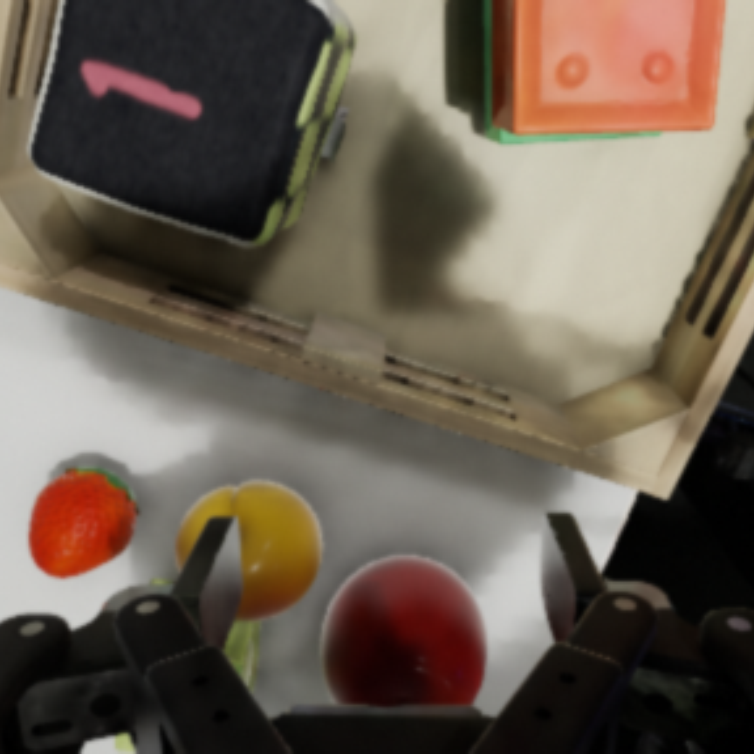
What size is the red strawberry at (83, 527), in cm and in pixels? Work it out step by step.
Real span ≈ 4.1 cm
Opposite edges: (58, 476), (101, 563)
Apparent span = √((101 − 58)² + (563 − 476)²) = 97 px
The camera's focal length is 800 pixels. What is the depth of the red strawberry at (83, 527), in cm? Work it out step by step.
Distance from the camera = focal length × real span / apparent span = 800 × 4.1 / 97 = 33.8 cm
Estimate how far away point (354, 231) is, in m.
0.326
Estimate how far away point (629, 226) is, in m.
0.326
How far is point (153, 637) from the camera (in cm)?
13.6
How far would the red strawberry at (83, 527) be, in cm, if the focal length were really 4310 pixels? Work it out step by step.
Distance from the camera = focal length × real span / apparent span = 4310 × 4.1 / 97 = 182.2 cm
